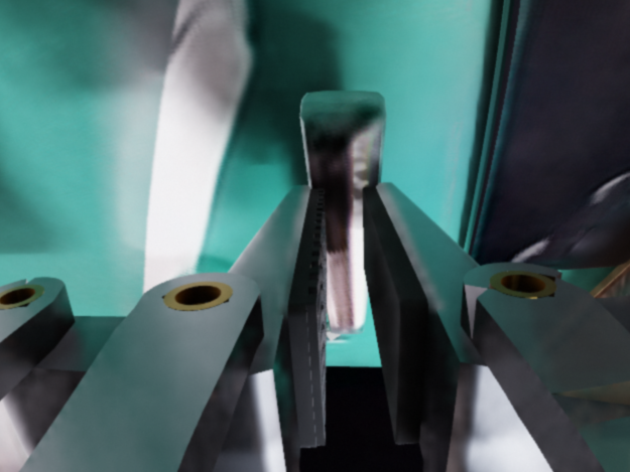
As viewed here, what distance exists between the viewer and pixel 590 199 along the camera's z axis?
134 millimetres

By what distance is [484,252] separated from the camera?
169mm

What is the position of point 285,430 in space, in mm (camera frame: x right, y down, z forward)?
(-3, 18, 41)

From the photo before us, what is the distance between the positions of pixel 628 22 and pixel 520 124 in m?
0.039

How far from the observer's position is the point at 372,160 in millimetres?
98

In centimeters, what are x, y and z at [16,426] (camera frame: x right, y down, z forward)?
(-3.1, 1.9, 3.8)

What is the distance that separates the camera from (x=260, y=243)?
0.067 meters

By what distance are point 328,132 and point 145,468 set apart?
0.079 meters

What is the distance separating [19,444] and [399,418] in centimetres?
9.7

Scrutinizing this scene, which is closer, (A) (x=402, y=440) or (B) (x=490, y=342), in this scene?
(B) (x=490, y=342)

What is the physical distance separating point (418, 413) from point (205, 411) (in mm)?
35

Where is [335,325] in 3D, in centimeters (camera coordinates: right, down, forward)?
(0.8, 3.8, 19.6)

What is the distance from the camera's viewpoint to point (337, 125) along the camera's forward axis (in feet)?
0.292

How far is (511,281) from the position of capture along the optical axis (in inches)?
1.55

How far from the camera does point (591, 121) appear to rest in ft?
0.341

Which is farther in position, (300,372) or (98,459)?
(300,372)

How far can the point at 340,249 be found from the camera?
0.439 ft

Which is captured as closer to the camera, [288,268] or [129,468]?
[129,468]

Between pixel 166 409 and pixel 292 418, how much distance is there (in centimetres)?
2.6

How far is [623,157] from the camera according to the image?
0.114 m
